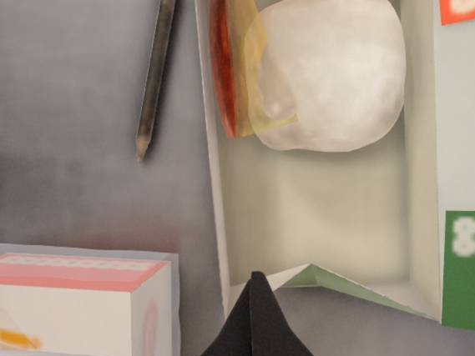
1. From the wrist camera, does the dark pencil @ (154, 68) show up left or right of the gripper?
Left
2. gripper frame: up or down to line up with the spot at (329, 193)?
Down
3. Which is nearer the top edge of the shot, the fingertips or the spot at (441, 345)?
The fingertips
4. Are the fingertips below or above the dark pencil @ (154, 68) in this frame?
Below
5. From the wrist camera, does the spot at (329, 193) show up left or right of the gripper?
Right
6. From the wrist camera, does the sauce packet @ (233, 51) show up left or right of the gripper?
Left
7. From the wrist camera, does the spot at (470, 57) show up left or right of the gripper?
Right
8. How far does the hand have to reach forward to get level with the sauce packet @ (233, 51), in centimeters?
11.3 centimeters
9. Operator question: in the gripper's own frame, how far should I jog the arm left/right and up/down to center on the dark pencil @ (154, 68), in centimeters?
5.6 centimeters to the left; 2.8 centimeters up
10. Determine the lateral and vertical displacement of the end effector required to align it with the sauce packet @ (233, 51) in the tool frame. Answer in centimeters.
1.1 centimeters to the left; 4.2 centimeters up
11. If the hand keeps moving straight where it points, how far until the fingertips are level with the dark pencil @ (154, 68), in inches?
5.6 inches
